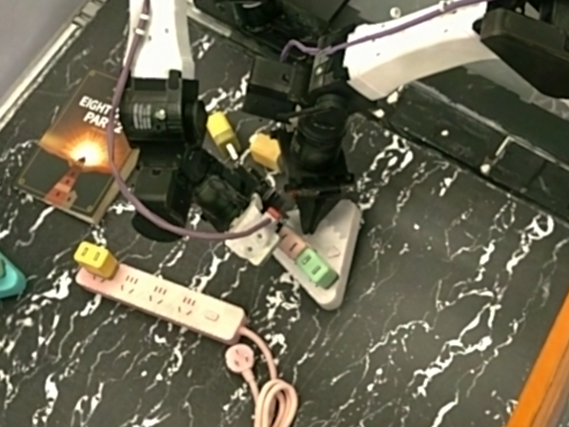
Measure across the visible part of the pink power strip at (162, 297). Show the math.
Physical size ~ 4.6 cm
Edges: (155, 316), (169, 282)
Apparent size = sqrt((169 - 155)**2 + (316 - 282)**2) = 37 px
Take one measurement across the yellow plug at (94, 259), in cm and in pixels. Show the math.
Physical size ~ 5.8 cm
Edges: (76, 252), (118, 269)
Apparent size = sqrt((118 - 76)**2 + (269 - 252)**2) = 45 px
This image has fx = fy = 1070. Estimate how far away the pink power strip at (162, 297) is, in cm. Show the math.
Depth = focal length * physical size / apparent size = 1070 * 4.6 / 37 = 133.0 cm
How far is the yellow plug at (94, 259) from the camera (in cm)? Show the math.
Depth = focal length * physical size / apparent size = 1070 * 5.8 / 45 = 137.9 cm
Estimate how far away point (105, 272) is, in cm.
134.6
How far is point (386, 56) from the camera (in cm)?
105.2
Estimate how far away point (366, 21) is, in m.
1.487
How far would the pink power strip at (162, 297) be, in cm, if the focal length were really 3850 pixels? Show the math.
Depth = focal length * physical size / apparent size = 3850 * 4.6 / 37 = 478.6 cm
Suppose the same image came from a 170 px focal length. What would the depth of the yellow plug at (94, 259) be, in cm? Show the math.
Depth = focal length * physical size / apparent size = 170 * 5.8 / 45 = 21.9 cm
